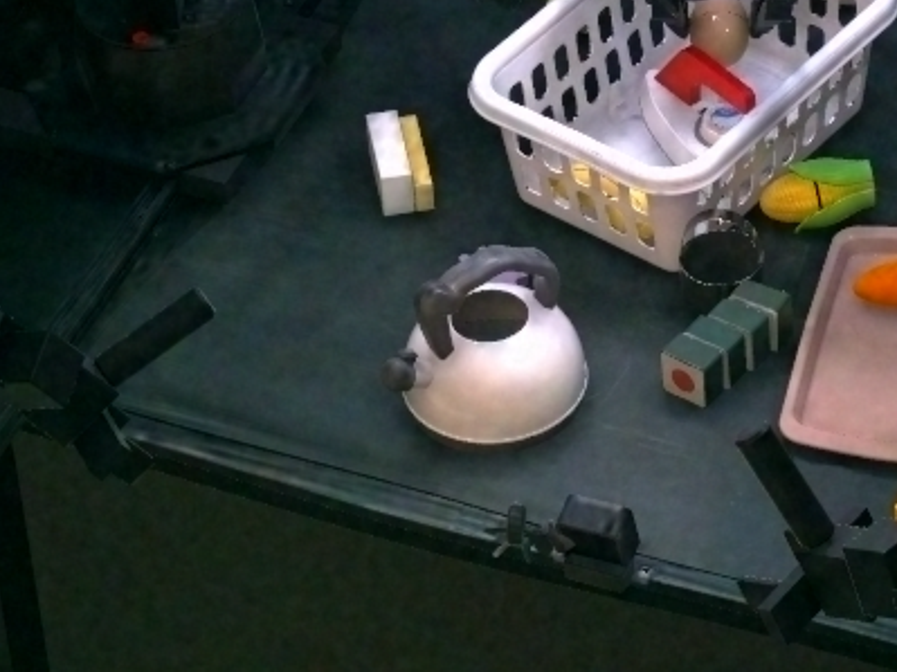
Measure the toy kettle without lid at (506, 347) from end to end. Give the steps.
True size ≈ 13.6 cm
Endpoints: (384, 387), (572, 326)
Size in pixels = sqrt((572 - 384)^2 + (387 - 326)^2) = 198 px
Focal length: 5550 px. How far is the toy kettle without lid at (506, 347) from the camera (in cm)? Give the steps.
Depth = focal length * true size / size in pixels = 5550 * 13.6 / 198 = 381.2 cm
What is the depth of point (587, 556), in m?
3.595
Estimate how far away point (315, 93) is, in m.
3.946
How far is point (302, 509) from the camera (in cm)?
368.8
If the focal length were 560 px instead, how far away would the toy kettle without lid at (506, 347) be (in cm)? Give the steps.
Depth = focal length * true size / size in pixels = 560 * 13.6 / 198 = 38.5 cm
